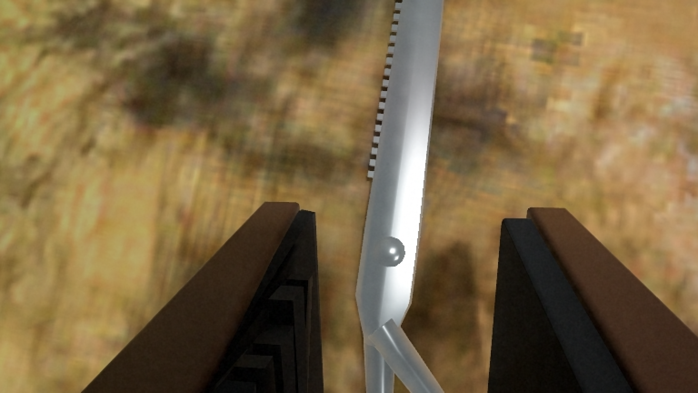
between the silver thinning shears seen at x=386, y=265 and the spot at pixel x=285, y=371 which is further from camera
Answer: silver thinning shears seen at x=386, y=265
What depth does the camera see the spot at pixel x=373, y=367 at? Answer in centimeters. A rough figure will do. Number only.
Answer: 9
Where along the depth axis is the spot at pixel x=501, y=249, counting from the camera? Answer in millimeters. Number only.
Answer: 62
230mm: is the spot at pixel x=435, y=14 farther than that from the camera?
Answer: No.
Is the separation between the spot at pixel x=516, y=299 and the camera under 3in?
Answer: Yes.
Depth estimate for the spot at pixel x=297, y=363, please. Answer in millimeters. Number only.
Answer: 45
